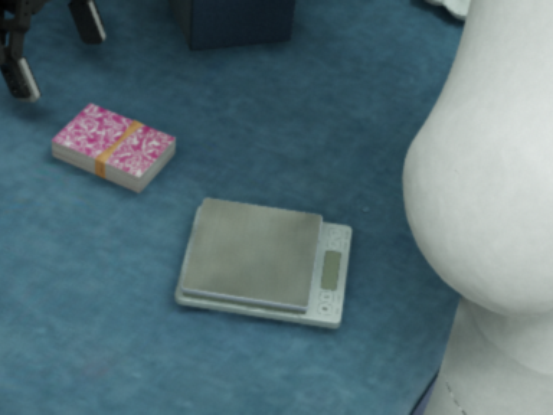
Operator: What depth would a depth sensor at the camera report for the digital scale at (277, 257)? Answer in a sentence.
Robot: That's 36.3 inches.
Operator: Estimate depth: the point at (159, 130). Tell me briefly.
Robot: About 41.3 inches from the camera.
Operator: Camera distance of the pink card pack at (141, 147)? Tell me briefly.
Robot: Approximately 39.5 inches.
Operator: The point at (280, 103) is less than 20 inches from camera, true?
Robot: No.
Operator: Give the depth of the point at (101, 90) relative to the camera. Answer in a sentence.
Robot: The depth is 42.7 inches.
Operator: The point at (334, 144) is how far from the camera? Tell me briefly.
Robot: Somewhere near 41.5 inches.
